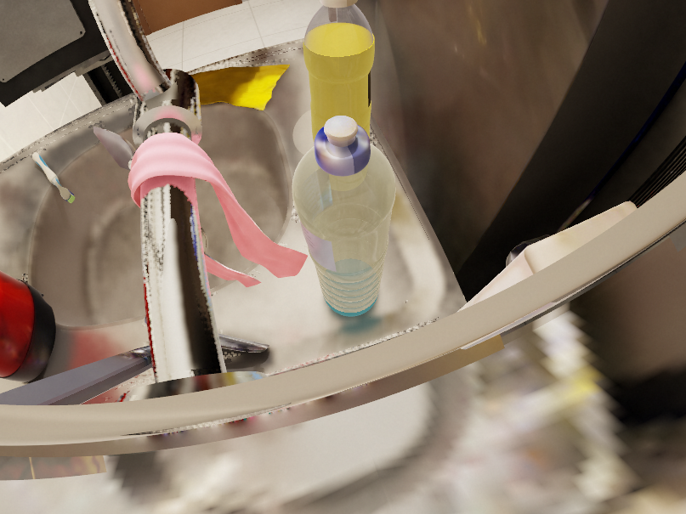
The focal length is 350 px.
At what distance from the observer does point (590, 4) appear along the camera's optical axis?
158 millimetres

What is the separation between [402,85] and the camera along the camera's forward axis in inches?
20.65

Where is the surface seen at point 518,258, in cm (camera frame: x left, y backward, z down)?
(-6.7, -12.4, 0.1)

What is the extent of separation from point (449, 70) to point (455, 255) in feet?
0.95

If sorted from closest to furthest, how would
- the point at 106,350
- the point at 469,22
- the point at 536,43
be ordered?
1. the point at 536,43
2. the point at 469,22
3. the point at 106,350

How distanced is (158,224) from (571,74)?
0.29 meters

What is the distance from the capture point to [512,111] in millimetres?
301

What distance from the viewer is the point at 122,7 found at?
0.279ft

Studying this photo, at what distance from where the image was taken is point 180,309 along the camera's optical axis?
0.301 ft

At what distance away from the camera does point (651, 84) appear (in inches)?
9.42

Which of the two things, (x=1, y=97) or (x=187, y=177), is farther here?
(x=1, y=97)

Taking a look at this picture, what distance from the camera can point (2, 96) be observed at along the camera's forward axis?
0.43 m

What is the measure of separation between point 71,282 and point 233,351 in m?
0.38

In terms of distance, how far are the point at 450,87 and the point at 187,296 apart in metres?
0.41

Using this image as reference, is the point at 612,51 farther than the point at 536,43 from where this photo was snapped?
No

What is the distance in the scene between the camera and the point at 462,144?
41.8 cm

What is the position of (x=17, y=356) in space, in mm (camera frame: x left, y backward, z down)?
(375, -275, 124)
